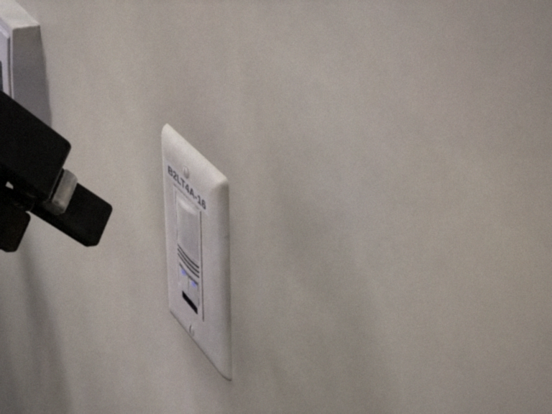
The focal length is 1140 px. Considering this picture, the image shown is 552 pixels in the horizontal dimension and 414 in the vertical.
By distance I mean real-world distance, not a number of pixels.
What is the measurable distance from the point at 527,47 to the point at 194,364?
37.3 centimetres

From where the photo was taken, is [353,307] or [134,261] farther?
[134,261]

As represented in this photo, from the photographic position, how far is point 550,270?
0.348 m

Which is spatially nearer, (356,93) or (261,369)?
(356,93)

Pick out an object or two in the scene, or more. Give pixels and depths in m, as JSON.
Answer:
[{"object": "light switch", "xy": [197, 227], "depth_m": 0.588}]

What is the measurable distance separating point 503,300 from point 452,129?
0.191ft

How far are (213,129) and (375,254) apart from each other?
144 millimetres

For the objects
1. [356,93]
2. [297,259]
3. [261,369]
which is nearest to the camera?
[356,93]

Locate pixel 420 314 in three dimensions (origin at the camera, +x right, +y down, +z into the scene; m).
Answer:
(0.053, 0.040, 0.422)

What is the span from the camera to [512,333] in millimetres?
373

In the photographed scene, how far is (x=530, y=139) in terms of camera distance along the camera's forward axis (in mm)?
342

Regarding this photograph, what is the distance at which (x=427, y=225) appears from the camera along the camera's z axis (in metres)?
0.404

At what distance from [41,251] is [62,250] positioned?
0.067 m

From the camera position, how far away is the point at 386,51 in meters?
0.402

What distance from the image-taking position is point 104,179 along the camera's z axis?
0.733 m

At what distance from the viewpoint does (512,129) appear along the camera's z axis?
1.145 ft

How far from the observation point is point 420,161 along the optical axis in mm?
398

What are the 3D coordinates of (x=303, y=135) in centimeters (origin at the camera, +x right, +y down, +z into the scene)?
(1.1, -3.0, 47.3)
